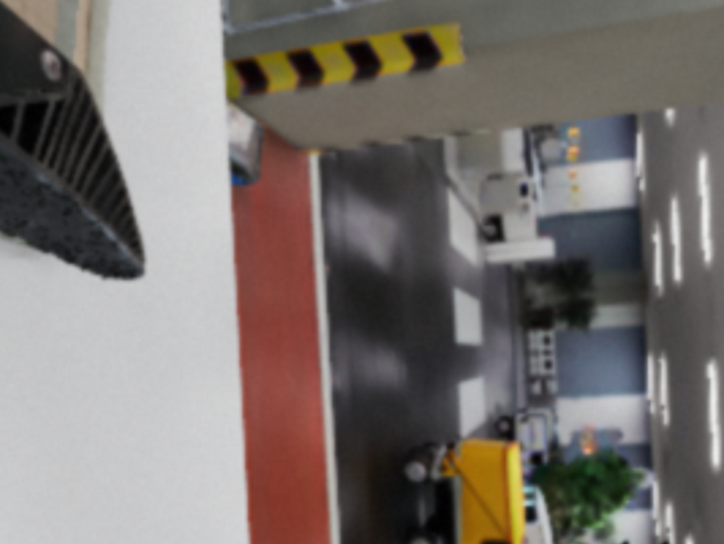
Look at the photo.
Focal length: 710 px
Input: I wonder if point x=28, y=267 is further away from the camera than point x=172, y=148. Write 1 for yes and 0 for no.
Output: 0
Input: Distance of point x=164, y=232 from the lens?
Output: 53.4 cm.
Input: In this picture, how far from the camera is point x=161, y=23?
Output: 56.6 cm.
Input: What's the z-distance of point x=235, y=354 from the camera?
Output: 61.4 cm.
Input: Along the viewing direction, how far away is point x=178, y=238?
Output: 55.0 cm.
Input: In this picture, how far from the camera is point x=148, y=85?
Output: 53.8 cm.
